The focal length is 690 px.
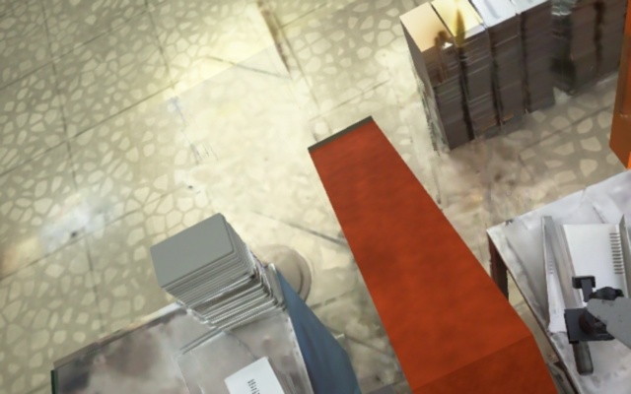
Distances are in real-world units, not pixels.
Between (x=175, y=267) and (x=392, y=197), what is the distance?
2.410 ft

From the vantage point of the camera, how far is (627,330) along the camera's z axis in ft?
4.042

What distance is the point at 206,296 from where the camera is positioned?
1650 mm

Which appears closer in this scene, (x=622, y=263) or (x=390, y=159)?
(x=622, y=263)

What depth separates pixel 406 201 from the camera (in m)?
1.968

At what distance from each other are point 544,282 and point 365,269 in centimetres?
44.3

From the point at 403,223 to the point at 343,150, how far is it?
2.084 feet

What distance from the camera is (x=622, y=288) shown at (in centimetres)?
156.4

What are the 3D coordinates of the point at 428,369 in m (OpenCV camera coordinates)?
(0.228, 0.349, 1.392)

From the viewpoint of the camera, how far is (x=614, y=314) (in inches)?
49.61

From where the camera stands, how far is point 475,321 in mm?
1444

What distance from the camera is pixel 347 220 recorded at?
6.675 feet

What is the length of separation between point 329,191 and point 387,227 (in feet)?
1.256

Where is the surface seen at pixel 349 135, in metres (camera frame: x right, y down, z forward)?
(0.125, -0.227, 2.537)

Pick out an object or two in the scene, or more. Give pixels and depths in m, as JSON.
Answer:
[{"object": "long red box", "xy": [454, 339], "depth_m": 1.430}]

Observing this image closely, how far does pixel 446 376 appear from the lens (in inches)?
53.65

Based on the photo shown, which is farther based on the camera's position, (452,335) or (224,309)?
(224,309)

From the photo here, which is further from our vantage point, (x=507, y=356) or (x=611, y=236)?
(x=611, y=236)
